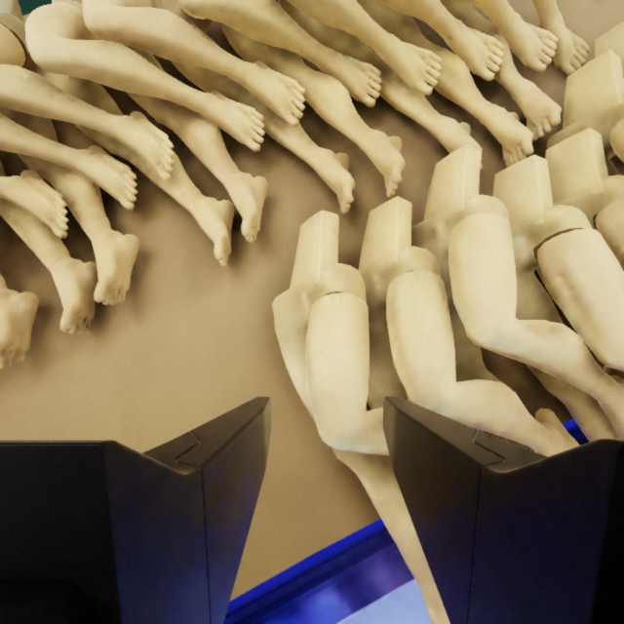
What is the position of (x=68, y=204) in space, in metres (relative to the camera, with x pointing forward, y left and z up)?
(0.185, 0.131, 0.058)

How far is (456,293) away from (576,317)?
0.147 ft

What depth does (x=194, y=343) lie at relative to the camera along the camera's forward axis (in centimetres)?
18.0

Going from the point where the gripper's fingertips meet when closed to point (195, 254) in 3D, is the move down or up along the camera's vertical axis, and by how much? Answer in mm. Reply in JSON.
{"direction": "up", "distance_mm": 64}

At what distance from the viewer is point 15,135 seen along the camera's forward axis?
0.16 m

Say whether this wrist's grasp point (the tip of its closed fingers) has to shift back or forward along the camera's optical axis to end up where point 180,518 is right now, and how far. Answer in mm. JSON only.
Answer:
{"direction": "back", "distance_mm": 59}

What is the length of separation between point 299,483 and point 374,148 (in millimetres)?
170

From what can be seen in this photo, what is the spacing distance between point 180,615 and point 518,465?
0.181 ft

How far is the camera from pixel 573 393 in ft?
0.51

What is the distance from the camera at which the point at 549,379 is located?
15.9cm

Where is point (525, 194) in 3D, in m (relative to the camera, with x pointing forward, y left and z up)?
(0.161, -0.100, 0.055)

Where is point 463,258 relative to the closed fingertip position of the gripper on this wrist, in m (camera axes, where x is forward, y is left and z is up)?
(0.025, -0.054, 0.052)

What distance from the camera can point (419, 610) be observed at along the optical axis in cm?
23.7

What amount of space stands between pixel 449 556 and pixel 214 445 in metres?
0.05

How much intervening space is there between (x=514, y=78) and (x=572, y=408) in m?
0.19

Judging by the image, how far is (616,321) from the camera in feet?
0.39

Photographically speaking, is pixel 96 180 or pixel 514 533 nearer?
pixel 514 533

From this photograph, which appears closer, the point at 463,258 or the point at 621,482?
the point at 621,482

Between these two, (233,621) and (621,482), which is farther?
(233,621)

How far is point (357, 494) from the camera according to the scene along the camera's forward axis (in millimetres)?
162

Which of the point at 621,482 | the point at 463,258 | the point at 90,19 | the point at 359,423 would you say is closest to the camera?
the point at 621,482

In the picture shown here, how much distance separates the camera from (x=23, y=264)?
19.2 centimetres

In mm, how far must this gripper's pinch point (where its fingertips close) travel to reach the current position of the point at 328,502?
80

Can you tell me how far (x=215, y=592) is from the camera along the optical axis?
2.39 inches

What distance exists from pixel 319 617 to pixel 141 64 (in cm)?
27.7

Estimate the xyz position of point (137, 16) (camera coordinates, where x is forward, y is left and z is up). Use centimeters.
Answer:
(15.9, 8.1, 13.8)

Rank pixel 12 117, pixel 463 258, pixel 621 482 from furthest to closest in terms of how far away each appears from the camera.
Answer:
pixel 12 117 > pixel 463 258 > pixel 621 482
